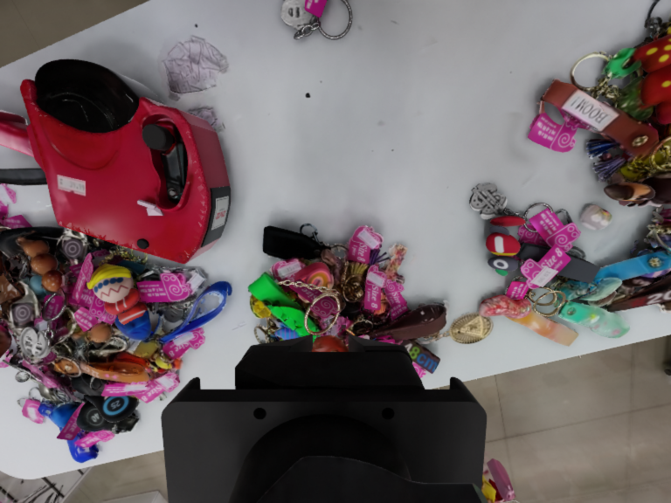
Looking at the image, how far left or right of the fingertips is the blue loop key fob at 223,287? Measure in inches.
left by 4.7 inches
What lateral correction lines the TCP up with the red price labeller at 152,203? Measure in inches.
left by 5.7 inches
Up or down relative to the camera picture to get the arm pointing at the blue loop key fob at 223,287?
up
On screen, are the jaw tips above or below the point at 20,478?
above
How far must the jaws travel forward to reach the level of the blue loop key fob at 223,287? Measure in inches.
3.6 inches
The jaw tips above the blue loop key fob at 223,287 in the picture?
no
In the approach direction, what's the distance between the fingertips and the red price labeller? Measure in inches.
1.3 inches
